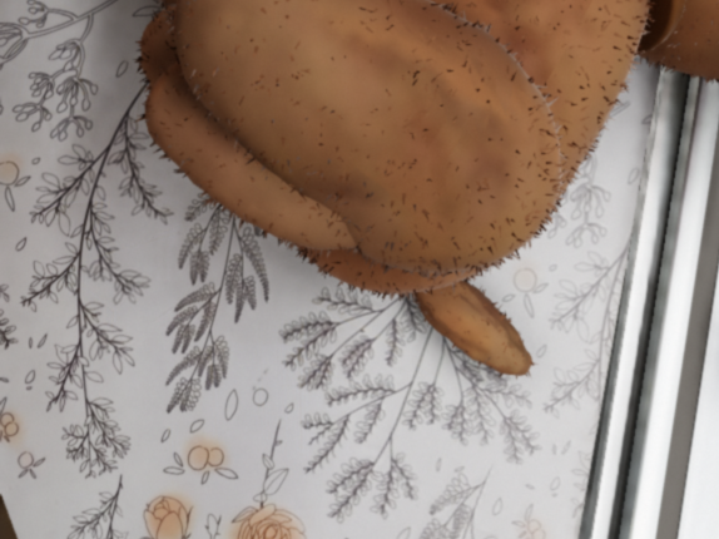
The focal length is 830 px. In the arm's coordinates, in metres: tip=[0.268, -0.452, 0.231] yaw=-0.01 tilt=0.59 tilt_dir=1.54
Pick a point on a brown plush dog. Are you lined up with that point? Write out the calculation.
Brown plush dog: pixel (449, 84)
Going straight down, the gripper lands at: (394, 364)
Offset right in the image: about 0.015 m
Offset up in the image: about 0.072 m
Image right, in the arm's axes = (cos(yaw), sin(yaw)) = (cos(-0.01), sin(-0.01)) = (1.000, -0.010)
Image up, in the arm's axes = (-sin(yaw), cos(yaw)) = (0.010, 1.000)
Move = offset right * image right + offset up * image up = 0.015 * (1.000, -0.010) + 0.072 * (0.010, 1.000) = (0.016, 0.072) m
Goal = tip + move = (0.268, -0.452) + (0.016, 0.072) = (0.284, -0.380) m
Distance to move = sqrt(0.016^2 + 0.072^2) = 0.074 m
Lined up (within 0.02 m)? 0.074 >= 0.02, so no
